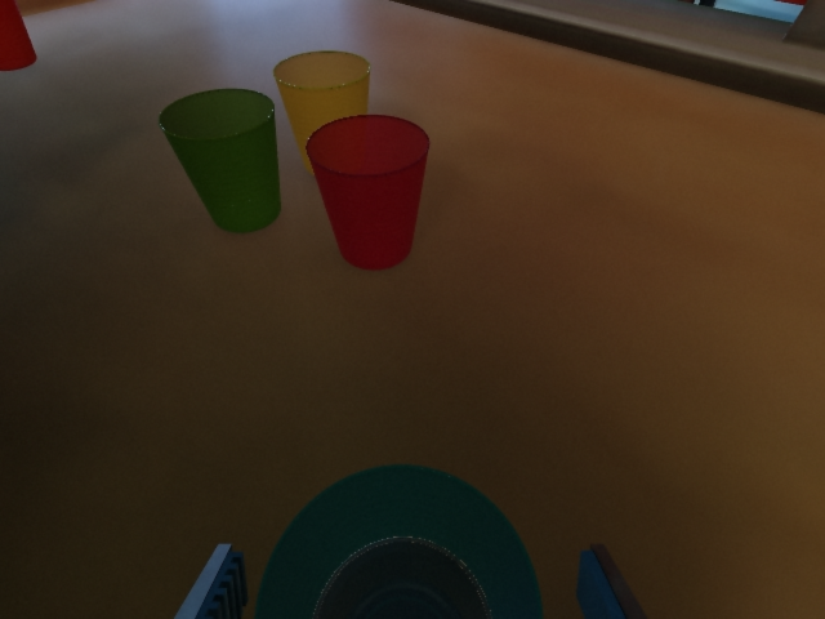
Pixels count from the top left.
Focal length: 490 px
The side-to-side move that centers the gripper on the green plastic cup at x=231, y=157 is 12 centimetres left.
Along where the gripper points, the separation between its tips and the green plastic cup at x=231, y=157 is 22 centimetres.
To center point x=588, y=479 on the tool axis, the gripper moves 9 centimetres right and 4 centimetres down.
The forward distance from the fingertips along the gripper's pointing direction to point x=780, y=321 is 18 centimetres.
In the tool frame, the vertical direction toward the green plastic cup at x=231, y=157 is up.
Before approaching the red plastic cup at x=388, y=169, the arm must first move 2 centimetres left and 11 centimetres up.
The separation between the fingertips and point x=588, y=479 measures 13 centimetres.
